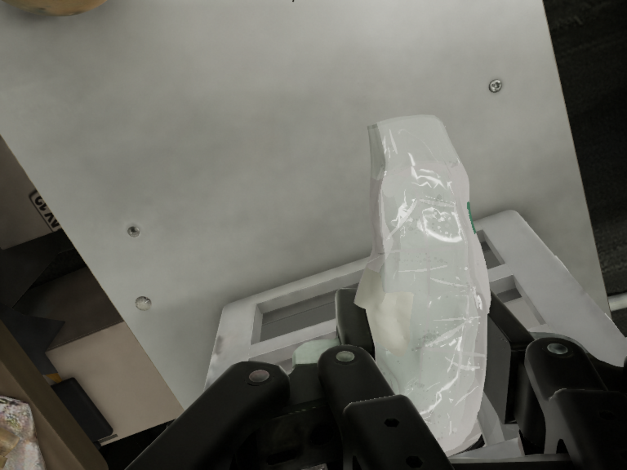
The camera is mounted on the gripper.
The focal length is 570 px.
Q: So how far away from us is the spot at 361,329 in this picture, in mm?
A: 138 millimetres or so.
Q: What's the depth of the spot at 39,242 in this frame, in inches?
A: I'd say 44.8 inches.
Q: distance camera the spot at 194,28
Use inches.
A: 11.5 inches.
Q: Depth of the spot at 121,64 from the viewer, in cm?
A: Looks like 30.0 centimetres.
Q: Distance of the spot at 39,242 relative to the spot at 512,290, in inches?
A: Around 42.0 inches.
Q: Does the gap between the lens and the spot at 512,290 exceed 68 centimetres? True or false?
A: False
